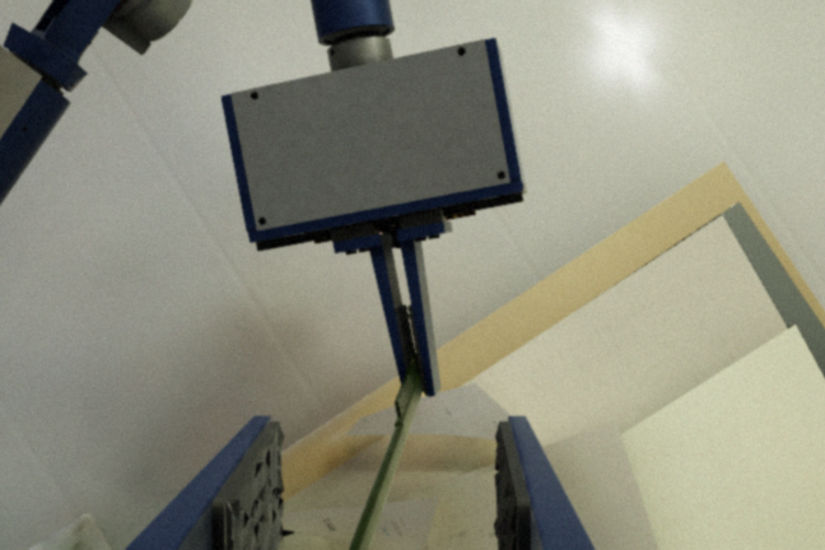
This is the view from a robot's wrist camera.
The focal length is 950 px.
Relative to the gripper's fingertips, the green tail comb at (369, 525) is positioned 17 mm to the left, 71 mm down and 159 mm forward.
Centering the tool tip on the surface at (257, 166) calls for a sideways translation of 91 mm to the left.
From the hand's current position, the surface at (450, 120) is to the right.
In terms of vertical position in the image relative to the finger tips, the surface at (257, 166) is further up.
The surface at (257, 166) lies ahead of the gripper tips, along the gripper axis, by 332 mm.
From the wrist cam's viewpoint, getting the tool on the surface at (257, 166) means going up.
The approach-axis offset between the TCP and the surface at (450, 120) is 319 mm.
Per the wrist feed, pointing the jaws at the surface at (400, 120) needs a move up.
